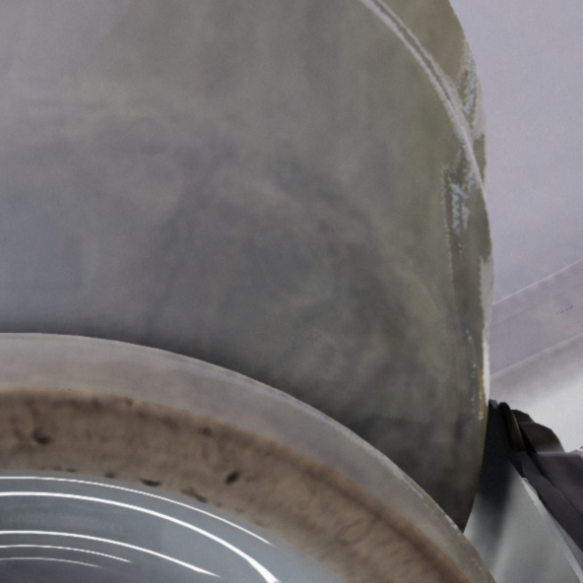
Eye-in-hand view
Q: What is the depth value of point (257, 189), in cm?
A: 11.2 cm
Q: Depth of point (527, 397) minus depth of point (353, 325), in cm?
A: 42.7 cm
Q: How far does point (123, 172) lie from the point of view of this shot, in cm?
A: 10.9 cm
